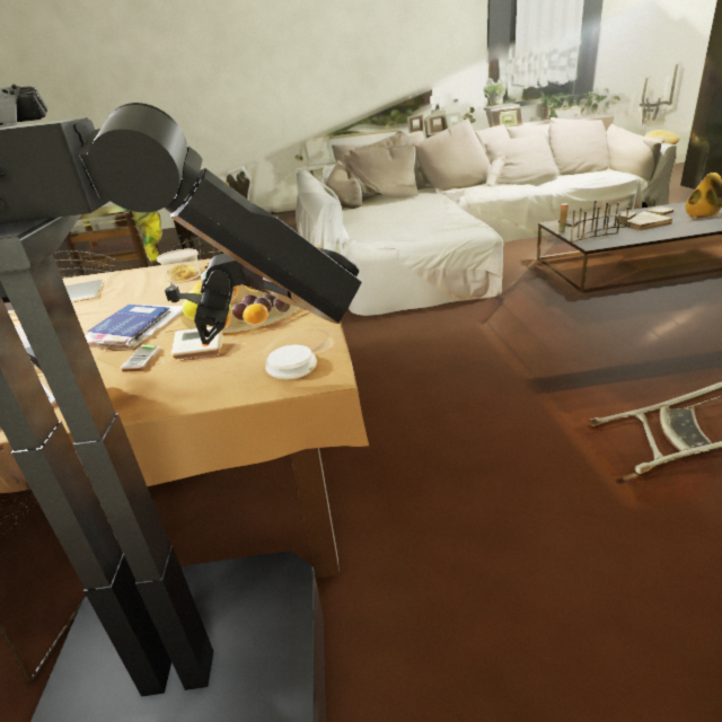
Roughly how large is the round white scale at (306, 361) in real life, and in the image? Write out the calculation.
Actual span ≈ 12.5 cm
Edges: (266, 362), (317, 362)
Span in pixels = 317 - 266 = 51 px
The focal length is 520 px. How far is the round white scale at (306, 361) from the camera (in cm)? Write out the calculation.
Distance = focal length · actual span / span in pixels = 520 · 12.5 / 51 = 127.5 cm
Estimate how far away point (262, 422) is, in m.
1.195
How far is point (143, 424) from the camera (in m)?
1.161
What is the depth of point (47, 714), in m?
1.108
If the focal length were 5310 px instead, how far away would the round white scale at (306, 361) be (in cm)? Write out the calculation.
Distance = focal length · actual span / span in pixels = 5310 · 12.5 / 51 = 1301.5 cm
